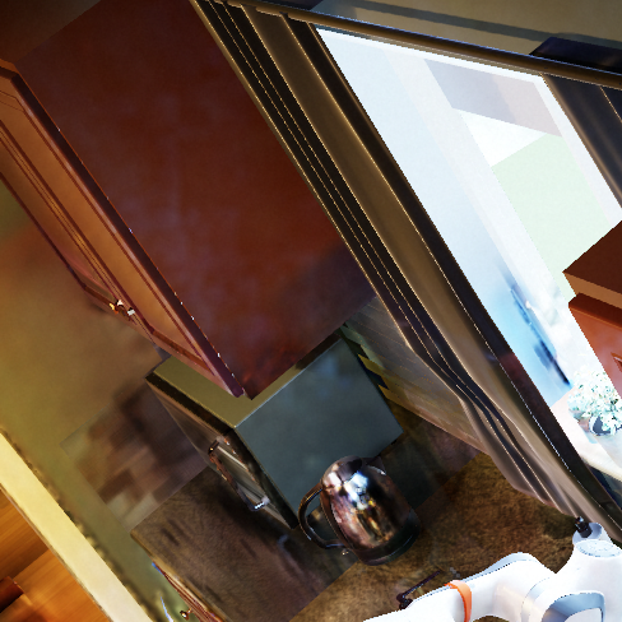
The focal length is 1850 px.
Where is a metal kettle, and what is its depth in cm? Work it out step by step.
Pixel: (372, 532)
Edge pixels: (327, 470), (385, 563)
Span in the image = √((385 - 327)² + (563 - 470)²) = 110 px
Actual span ≈ 22.8 cm
Depth = focal length × actual span / span in the image = 1850 × 22.8 / 110 = 383.5 cm
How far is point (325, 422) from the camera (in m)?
4.040
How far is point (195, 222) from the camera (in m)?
3.419
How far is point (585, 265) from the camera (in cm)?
171.9
